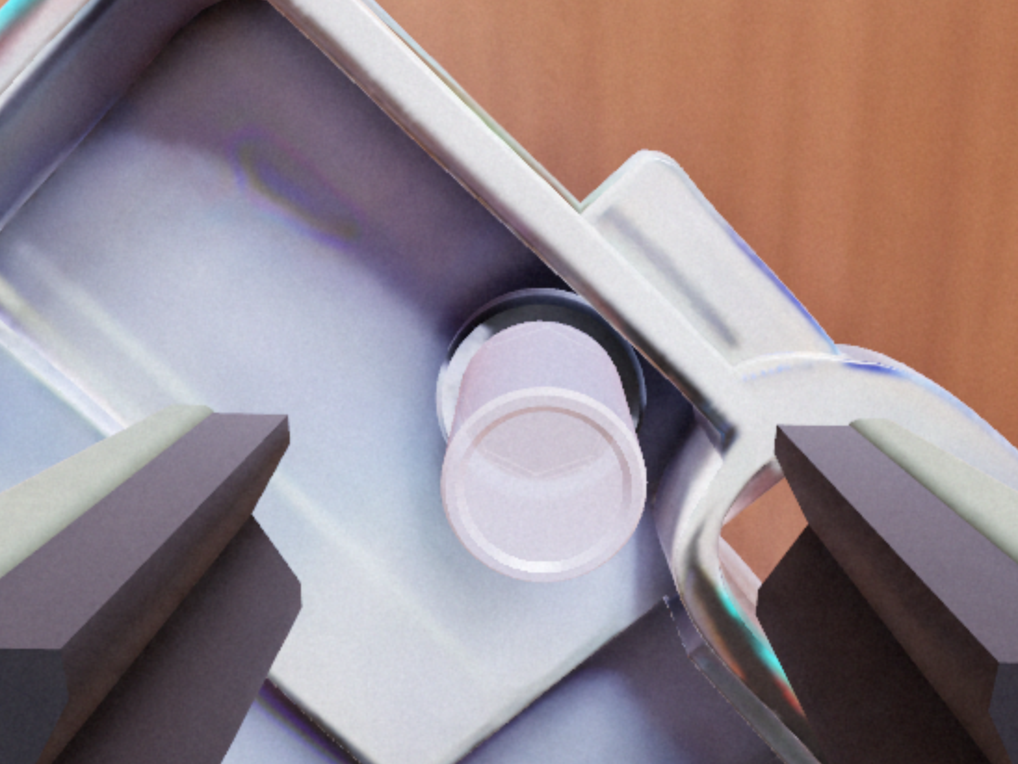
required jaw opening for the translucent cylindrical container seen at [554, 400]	0.024 m
